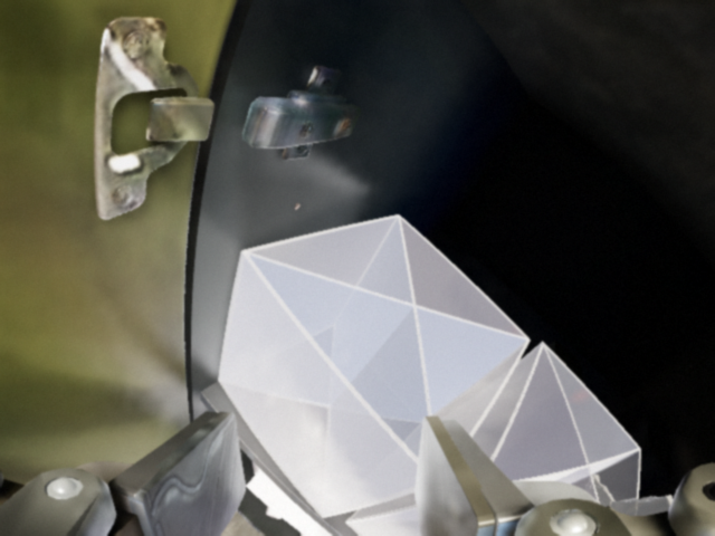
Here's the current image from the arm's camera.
### How much should the claw move across and up or down to aim at the translucent faceted container @ x=313, y=312?
A: 2.0cm to the left / 2.8cm down B: 2.0cm to the right / 2.8cm up C: 2.0cm to the left / 2.8cm up D: 2.0cm to the right / 2.8cm down
C: 2.0cm to the left / 2.8cm up

### Needed: the hand-frame displacement taking the fingertips to point x=293, y=53.
A: 1.7cm to the left / 12.6cm up / 2.6cm forward B: 1.7cm to the left / 12.6cm down / 2.6cm forward
A: 1.7cm to the left / 12.6cm up / 2.6cm forward

### how much sideways and how much vertical for the gripper to target point x=316, y=216
A: 2.0cm to the left / 9.0cm up B: 2.0cm to the left / 9.0cm down
A: 2.0cm to the left / 9.0cm up

### How should the jaws travel relative to themselves to get to point x=311, y=38?
A: 1.1cm to the left / 13.3cm down / 2.5cm forward B: 1.1cm to the left / 13.3cm up / 2.5cm forward
B: 1.1cm to the left / 13.3cm up / 2.5cm forward

